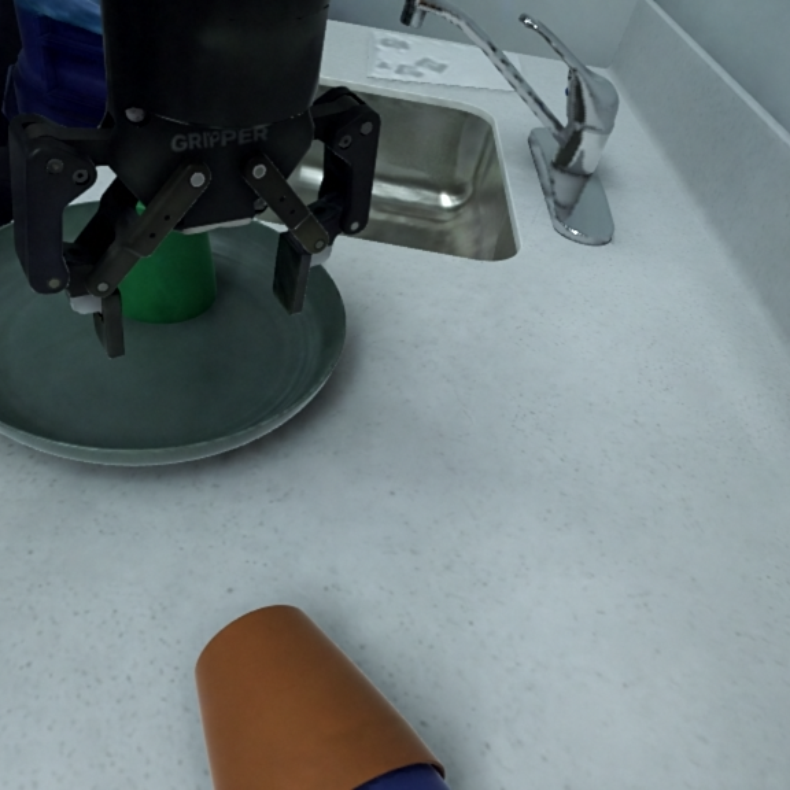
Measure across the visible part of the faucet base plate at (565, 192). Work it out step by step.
Real size: about 6.1 cm
Opposite edges: (543, 194), (599, 177)
Size in pixels = sqrt((599 - 543)^2 + (194 - 177)^2) = 59 px
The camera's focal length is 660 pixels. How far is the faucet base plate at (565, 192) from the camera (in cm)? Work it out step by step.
Distance from the camera = focal length * real size / size in pixels = 660 * 6.1 / 59 = 68.2 cm
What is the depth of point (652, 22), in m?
0.90
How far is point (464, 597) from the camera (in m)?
0.33
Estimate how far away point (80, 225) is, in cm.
48.4
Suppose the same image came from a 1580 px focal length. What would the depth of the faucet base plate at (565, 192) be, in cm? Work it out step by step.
Distance from the camera = focal length * real size / size in pixels = 1580 * 6.1 / 59 = 163.4 cm
